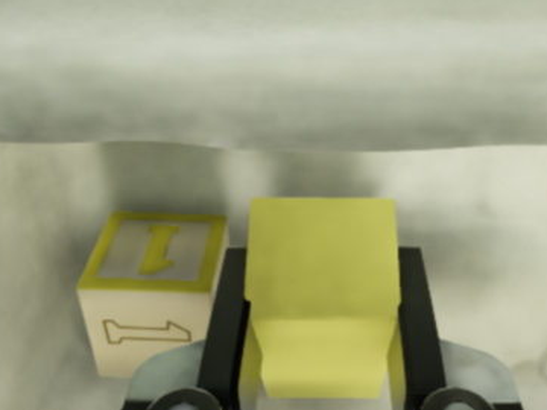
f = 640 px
From where this photo was taken, how far away is the spot at pixel <275, 211>? Use centimeters. Just the number.
12.7
Is the yellow block at <336, 269> more distant from the camera than 26 cm? (yes/no)
No.
Give the 3D distance separating the spot at pixel <140, 148> and the yellow block at <336, 269>. Use centimeters. Just the number.
6.4
What's the z-distance of the spot at pixel <287, 322> from the camera? Use centimeters. Just the number.
11.7
depth of the spot at pixel <8, 239>
Use centimeters. Just the number.
14.9
What's the 3D distance the spot at pixel <8, 239> to the spot at pixel <494, 292>? Use centimeters. Just the number.
12.6
the spot at pixel <313, 35> or the spot at pixel <140, 148> nearer to camera
spot at pixel <313, 35>
